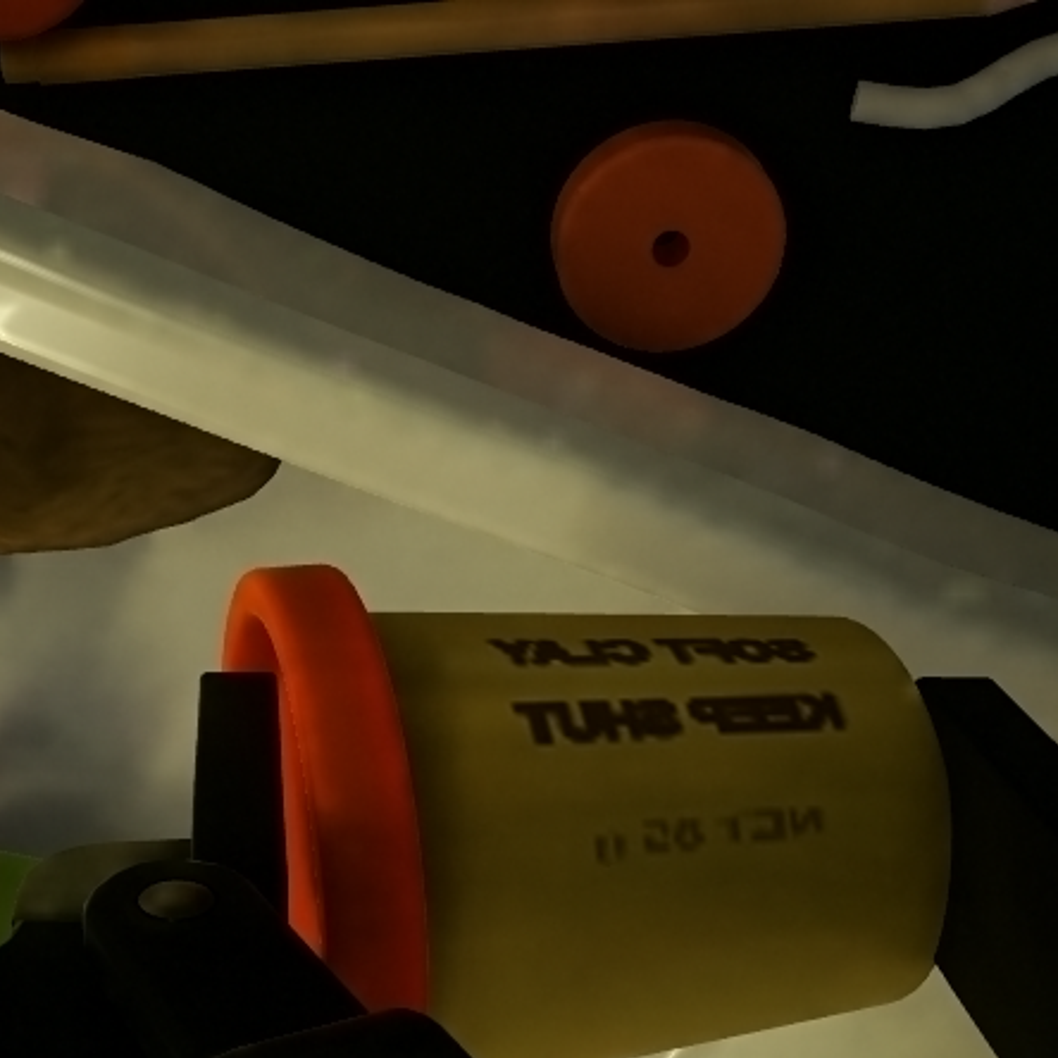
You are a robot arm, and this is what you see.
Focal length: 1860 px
Query: Can you tell how far the orange disc near (732, 218) is from the camera (millimeters)?
Result: About 297 mm.
Query: How broad is the orange disc near (732, 218) (millimeters)?
Result: 36 mm or so.
